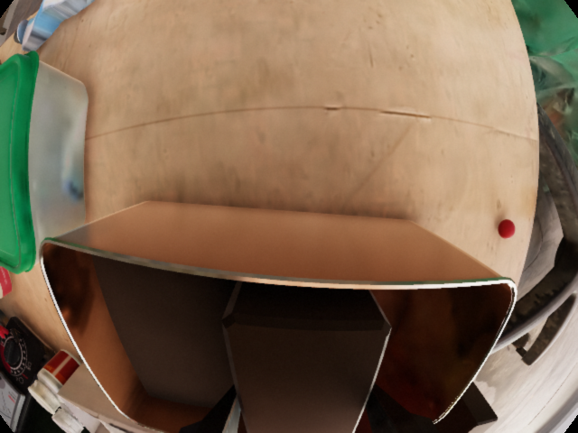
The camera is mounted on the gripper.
[INFO] estimated 3D distance, the white capped red bottle at x=63, y=369 to the green lidded tub at x=51, y=208: 23 cm.
[INFO] sensor-to-green lidded tub at x=51, y=208 distance: 10 cm.
[INFO] camera distance the white capped red bottle at x=63, y=369 minus pixel x=217, y=23: 4 cm.
[INFO] distance camera to pixel x=252, y=178: 14 cm.
[INFO] pixel x=318, y=202 camera distance: 14 cm.
[INFO] depth reading for pixel x=217, y=214: 12 cm.
